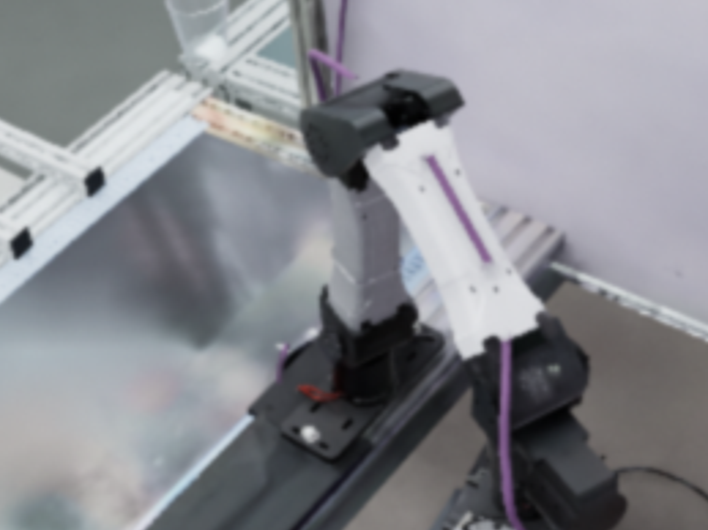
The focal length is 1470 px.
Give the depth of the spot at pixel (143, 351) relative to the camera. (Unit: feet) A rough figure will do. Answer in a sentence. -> It's roughly 5 feet from the lens.
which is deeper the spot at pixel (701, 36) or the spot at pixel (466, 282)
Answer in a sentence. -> The farther one is the spot at pixel (701, 36).
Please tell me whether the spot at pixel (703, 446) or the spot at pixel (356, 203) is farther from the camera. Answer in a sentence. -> The spot at pixel (703, 446) is the farther one.
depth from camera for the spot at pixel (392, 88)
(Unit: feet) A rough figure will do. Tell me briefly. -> About 4 feet.
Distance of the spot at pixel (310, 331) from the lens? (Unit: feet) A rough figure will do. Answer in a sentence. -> It's roughly 5 feet from the lens.
